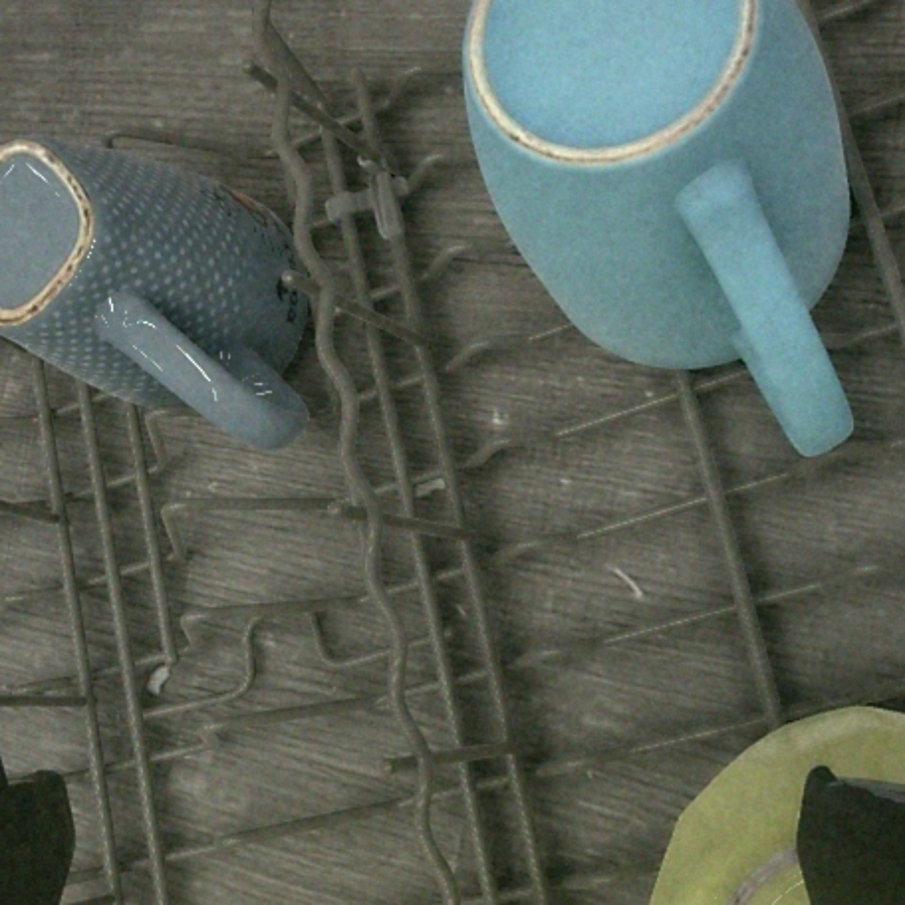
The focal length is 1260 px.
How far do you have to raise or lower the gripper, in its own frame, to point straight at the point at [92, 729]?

The TCP, moving up or down in gripper coordinates to center on the point at [92, 729], needs to go 161 millimetres down.

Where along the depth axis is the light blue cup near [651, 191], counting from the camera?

The estimated depth of the light blue cup near [651, 191] from the camera is 240 millimetres.

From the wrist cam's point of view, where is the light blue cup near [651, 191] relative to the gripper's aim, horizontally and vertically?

Pointing the fingers straight at the light blue cup near [651, 191] calls for a shift of 39 millimetres right and 24 millimetres up.

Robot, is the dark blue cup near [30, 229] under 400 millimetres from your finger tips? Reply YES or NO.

YES

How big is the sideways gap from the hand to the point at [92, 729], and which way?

The horizontal offset in the image from the tool tip to the point at [92, 729] is 111 millimetres left.

